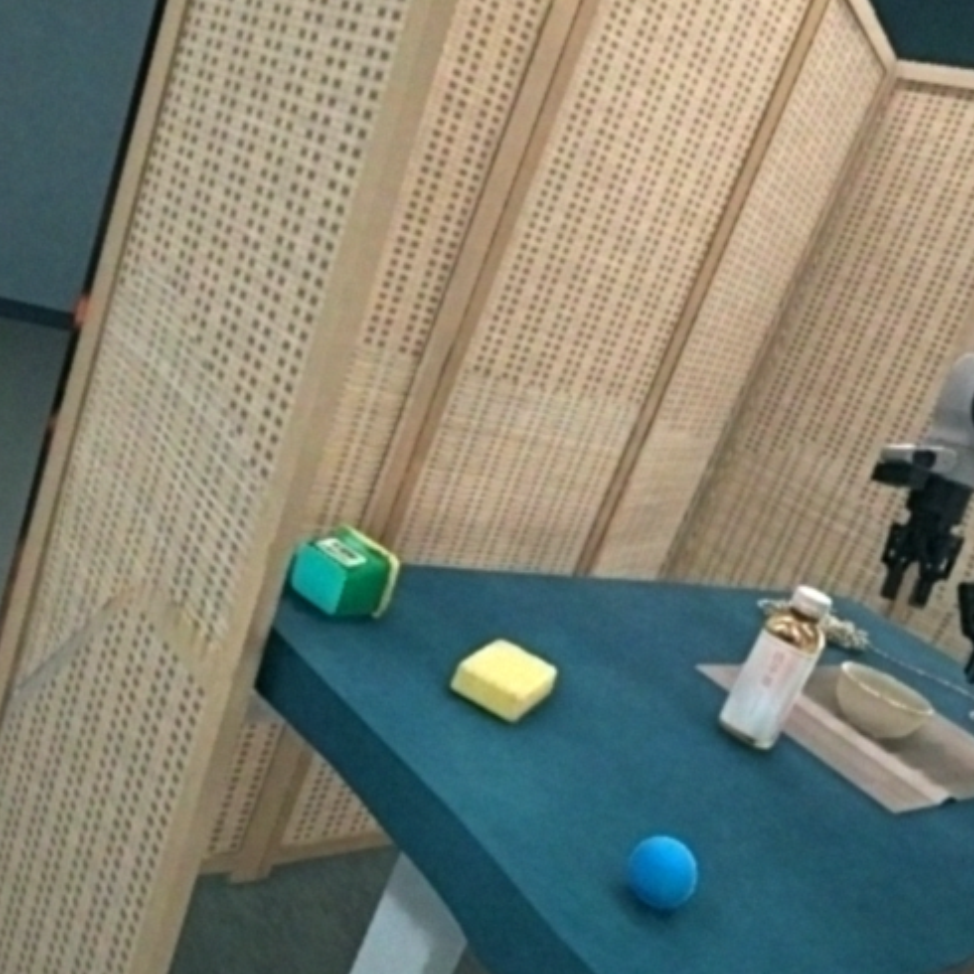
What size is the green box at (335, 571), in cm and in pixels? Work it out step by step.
True span ≈ 9.9 cm
Edge pixels: (300, 548), (381, 600)
Span in pixels = √((381 - 300)² + (600 - 548)²) = 96 px
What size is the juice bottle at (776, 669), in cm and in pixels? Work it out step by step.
True span ≈ 15.3 cm
Edge pixels: (742, 739), (804, 614)
Span in pixels = √((804 - 742)² + (739 - 614)²) = 140 px
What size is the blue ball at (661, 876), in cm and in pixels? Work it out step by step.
True span ≈ 5.0 cm
Edge pixels: (661, 837), (661, 908)
Span in pixels = 908 - 837 = 71 px
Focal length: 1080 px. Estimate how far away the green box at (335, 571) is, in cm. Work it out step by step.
Depth = focal length · true span / span in pixels = 1080 · 9.9 / 96 = 111.4 cm
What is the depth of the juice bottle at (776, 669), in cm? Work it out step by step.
Depth = focal length · true span / span in pixels = 1080 · 15.3 / 140 = 118.0 cm
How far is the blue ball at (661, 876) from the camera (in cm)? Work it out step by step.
Depth = focal length · true span / span in pixels = 1080 · 5.0 / 71 = 76.1 cm
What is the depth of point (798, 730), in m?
1.28
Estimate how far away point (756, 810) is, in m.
1.03
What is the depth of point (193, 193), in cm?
111.8
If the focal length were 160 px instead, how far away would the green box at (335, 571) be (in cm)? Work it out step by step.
Depth = focal length · true span / span in pixels = 160 · 9.9 / 96 = 16.5 cm
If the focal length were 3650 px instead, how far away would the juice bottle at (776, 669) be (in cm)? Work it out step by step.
Depth = focal length · true span / span in pixels = 3650 · 15.3 / 140 = 398.9 cm
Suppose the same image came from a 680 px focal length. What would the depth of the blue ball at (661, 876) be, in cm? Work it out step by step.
Depth = focal length · true span / span in pixels = 680 · 5.0 / 71 = 47.9 cm
